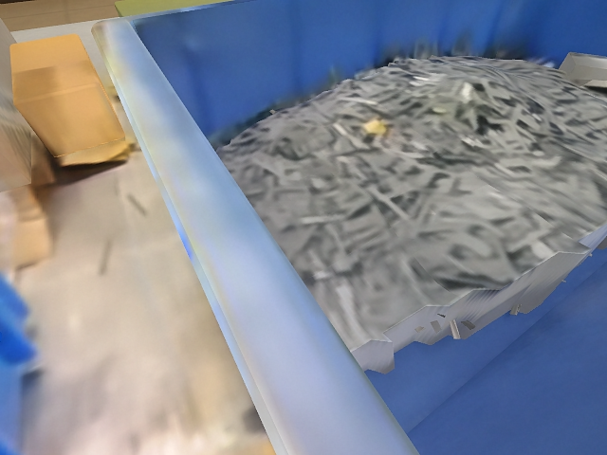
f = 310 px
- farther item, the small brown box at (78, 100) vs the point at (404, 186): the small brown box at (78, 100)
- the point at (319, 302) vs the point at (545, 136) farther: the point at (545, 136)
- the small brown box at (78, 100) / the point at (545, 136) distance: 28 cm
